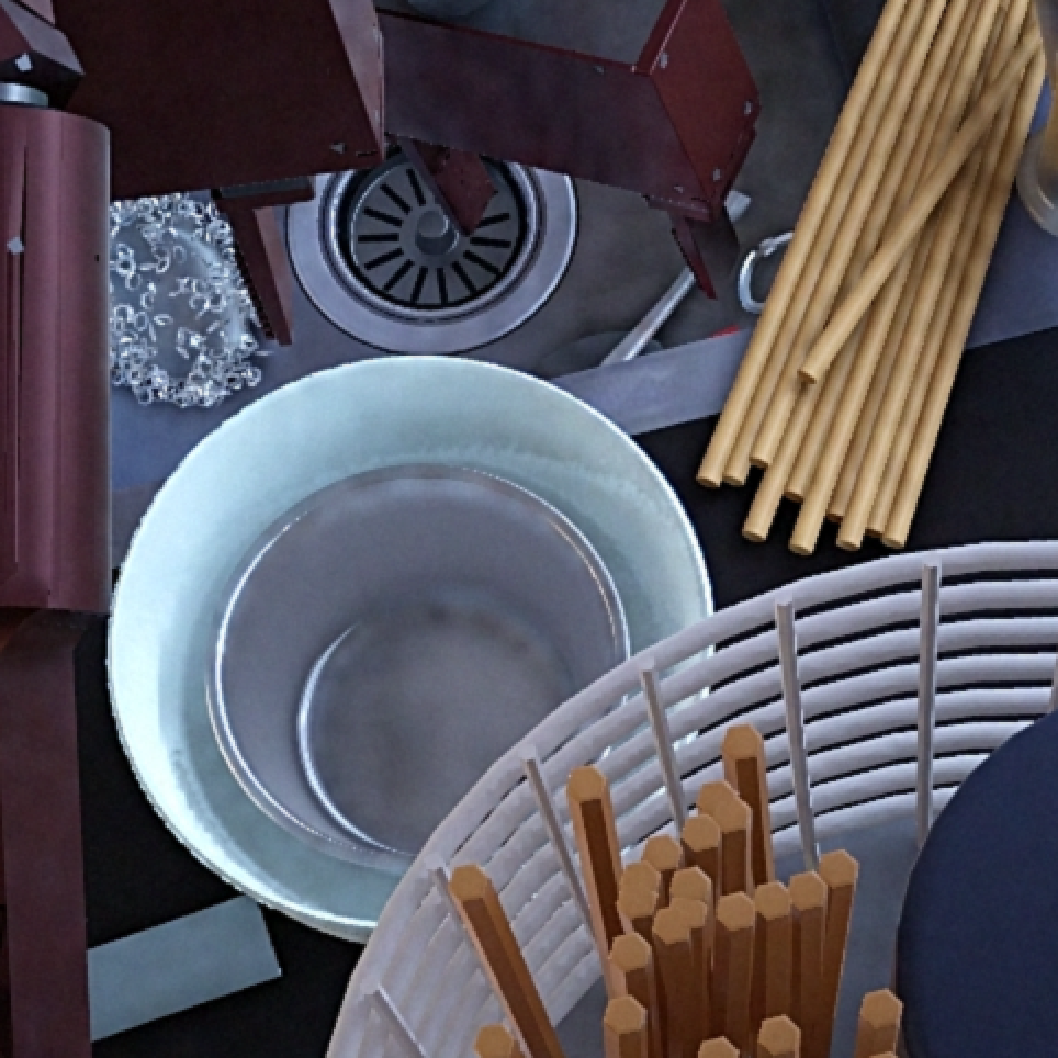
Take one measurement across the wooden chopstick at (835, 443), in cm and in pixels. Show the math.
True size ≈ 10.8 cm
Endpoints: (798, 553), (902, 252)
Apparent size = √((902 − 798)² + (553 − 252)²) = 318 px
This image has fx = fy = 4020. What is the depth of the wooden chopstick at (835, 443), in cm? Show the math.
Depth = focal length × true size / apparent size = 4020 × 10.8 / 318 = 136.5 cm
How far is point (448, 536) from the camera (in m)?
1.257
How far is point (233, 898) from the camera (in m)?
1.258
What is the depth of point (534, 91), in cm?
130.4
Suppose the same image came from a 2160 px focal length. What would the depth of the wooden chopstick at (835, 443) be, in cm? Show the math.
Depth = focal length × true size / apparent size = 2160 × 10.8 / 318 = 73.4 cm
